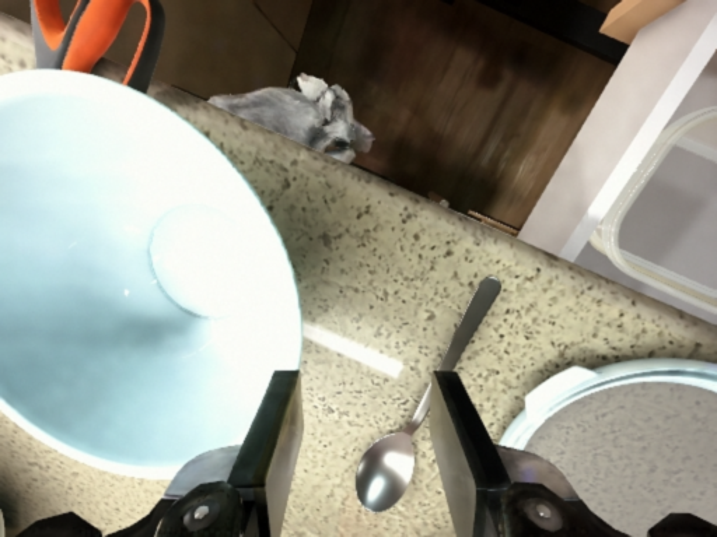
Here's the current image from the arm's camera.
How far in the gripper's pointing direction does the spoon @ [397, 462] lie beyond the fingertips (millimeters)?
109 mm
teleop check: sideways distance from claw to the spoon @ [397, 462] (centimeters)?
2.7 cm to the right
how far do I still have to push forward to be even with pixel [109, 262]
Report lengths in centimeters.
11.9 cm
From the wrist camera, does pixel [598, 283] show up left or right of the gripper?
right
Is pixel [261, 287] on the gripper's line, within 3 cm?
no
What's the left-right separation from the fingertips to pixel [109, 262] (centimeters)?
16.4 cm to the left
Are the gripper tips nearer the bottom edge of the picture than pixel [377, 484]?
no
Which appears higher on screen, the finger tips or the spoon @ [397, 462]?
the finger tips
